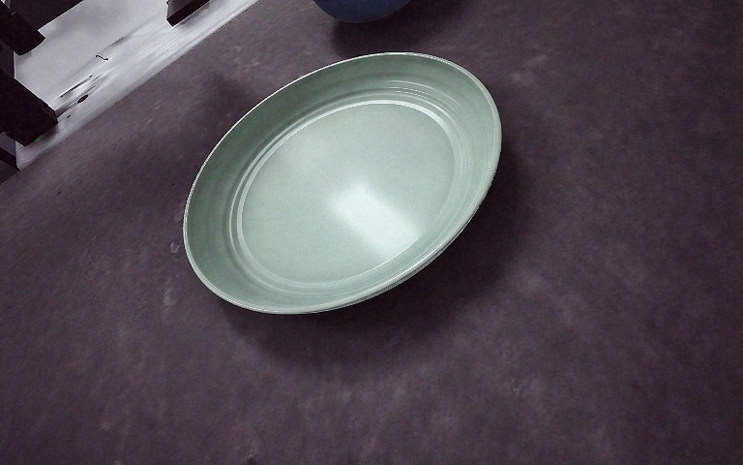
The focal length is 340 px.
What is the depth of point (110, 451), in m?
0.17
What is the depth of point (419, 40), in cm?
29.0
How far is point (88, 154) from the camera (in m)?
0.38
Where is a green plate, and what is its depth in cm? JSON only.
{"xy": [367, 177], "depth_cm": 21.4}
